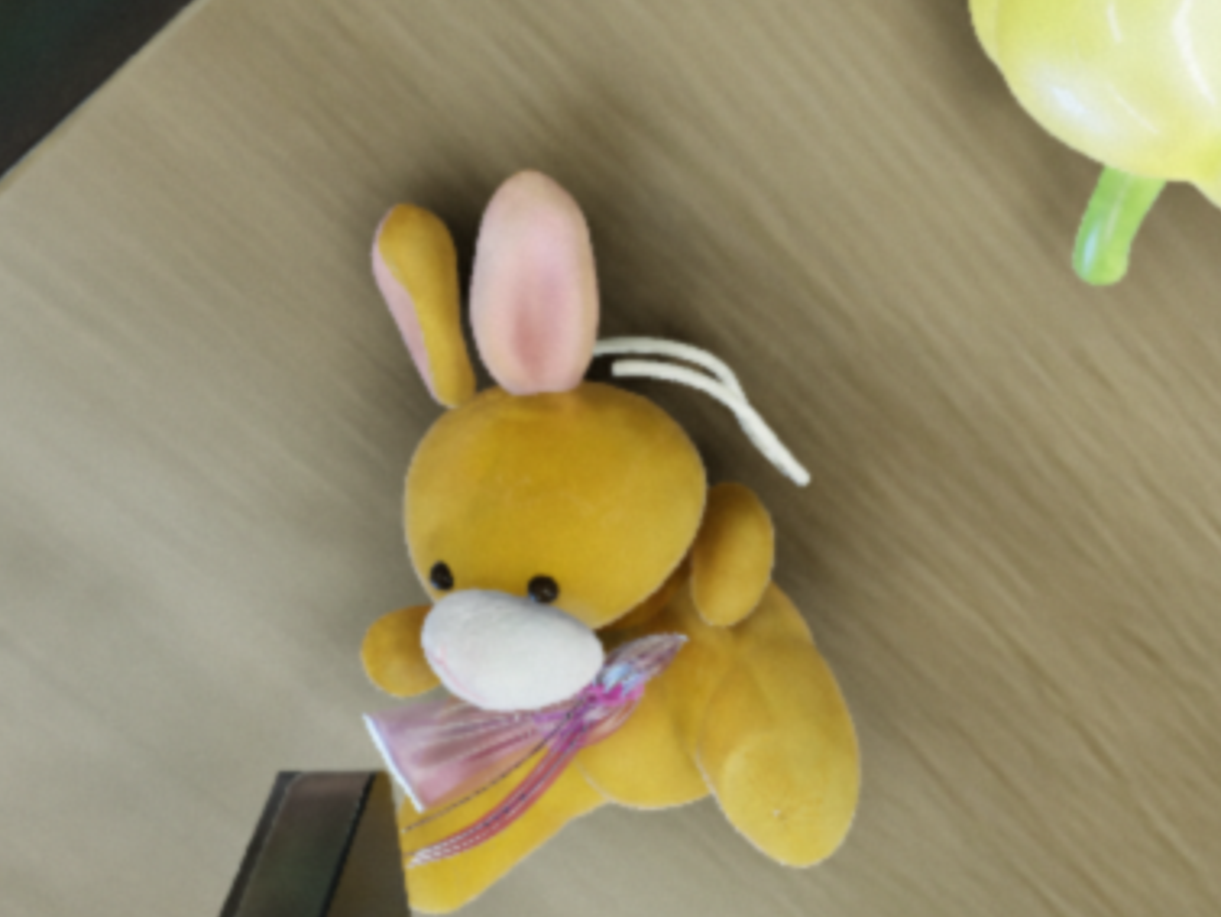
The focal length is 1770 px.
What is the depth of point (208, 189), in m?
0.21
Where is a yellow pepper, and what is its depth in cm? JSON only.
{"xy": [1180, 17], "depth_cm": 15.1}
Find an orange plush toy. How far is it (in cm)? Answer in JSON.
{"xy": [704, 691], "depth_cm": 20.2}
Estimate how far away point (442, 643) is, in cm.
19.2
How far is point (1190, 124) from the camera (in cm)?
15.4
